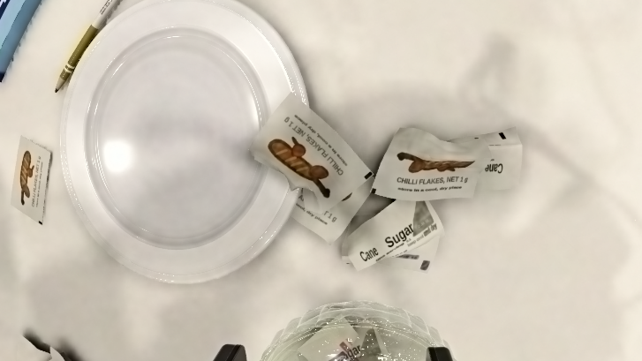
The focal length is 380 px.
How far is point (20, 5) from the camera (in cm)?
18.1
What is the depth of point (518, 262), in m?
0.23
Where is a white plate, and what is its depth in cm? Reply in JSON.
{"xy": [167, 119], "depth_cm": 21.4}
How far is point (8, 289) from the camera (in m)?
0.24
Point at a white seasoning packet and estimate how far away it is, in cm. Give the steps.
Position in the image: (308, 151)
Endpoints: (268, 119), (347, 195)
Apparent size = sqrt((347 - 268)**2 + (195 - 119)**2) = 110 px
Real size ~ 6.2 cm
Distance = focal length * real size / apparent size = 380 * 6.2 / 110 = 21.4 cm
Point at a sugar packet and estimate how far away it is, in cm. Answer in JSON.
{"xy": [507, 167], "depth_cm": 21.2}
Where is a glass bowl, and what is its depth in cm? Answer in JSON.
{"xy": [332, 309], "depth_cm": 19.0}
